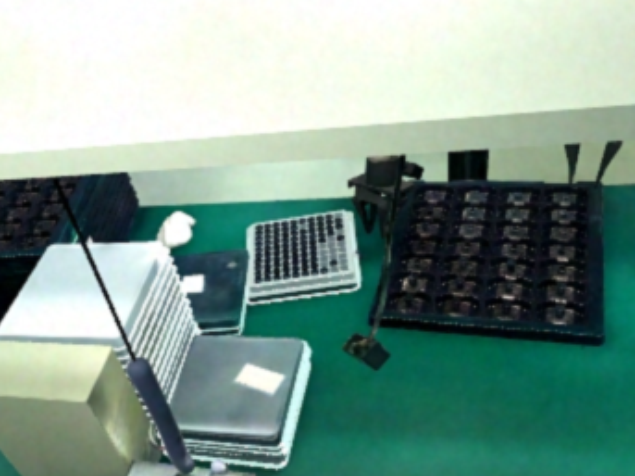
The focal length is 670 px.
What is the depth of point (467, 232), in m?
1.270
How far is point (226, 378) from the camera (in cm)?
109.1
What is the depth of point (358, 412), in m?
1.059
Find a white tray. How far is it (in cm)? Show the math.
Pixel: (334, 278)
Edges: (248, 263), (357, 249)
Size in the image = √((357 − 248)² + (263 − 249)²) = 110 px
Actual size ≈ 21.2 cm
Depth = focal length × actual size ÷ size in the image = 670 × 21.2 ÷ 110 = 129.1 cm
